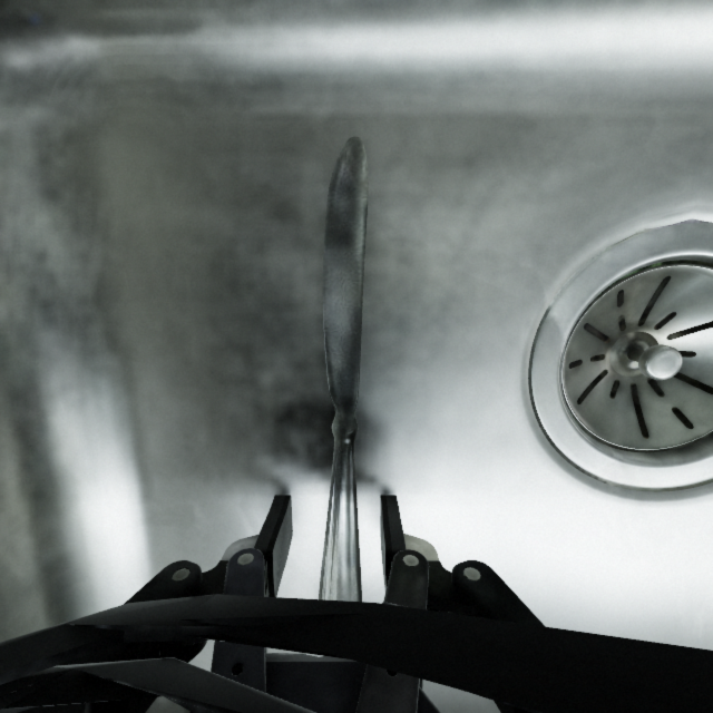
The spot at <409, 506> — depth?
Roughly 16.1 cm.
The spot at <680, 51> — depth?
Roughly 11.2 cm.
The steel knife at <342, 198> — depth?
Roughly 13.3 cm.
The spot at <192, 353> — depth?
Roughly 15.2 cm.
